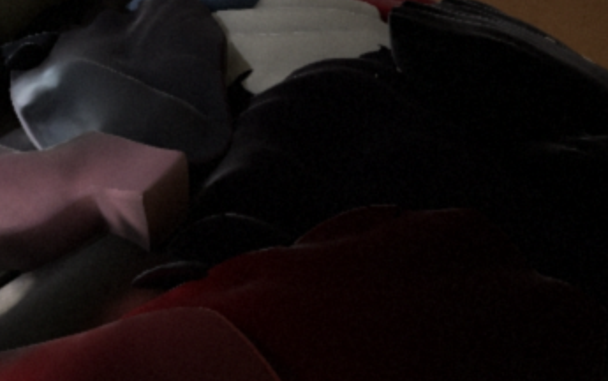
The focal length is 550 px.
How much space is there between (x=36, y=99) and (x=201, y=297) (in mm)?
198

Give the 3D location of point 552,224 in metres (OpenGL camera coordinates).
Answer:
(0.115, -0.016, -0.264)

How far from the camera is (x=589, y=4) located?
55.0 centimetres

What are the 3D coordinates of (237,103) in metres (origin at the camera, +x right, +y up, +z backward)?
(-0.039, 0.049, -0.313)

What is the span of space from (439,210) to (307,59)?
0.135 m

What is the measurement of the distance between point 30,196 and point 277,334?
140 mm

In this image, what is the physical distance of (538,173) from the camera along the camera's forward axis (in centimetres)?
27.4

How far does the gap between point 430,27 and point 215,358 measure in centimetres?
24.2

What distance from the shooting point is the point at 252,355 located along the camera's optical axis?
0.471 ft

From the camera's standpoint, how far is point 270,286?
0.591 feet

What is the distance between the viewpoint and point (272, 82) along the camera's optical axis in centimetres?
31.9

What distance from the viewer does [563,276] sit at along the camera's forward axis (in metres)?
0.251

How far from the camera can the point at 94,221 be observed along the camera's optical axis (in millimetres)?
243

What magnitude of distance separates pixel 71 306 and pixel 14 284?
68mm

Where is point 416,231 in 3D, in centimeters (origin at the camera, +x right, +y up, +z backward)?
(4.5, -1.7, -22.5)

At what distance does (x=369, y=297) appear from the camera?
0.190 meters

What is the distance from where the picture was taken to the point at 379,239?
0.217 meters
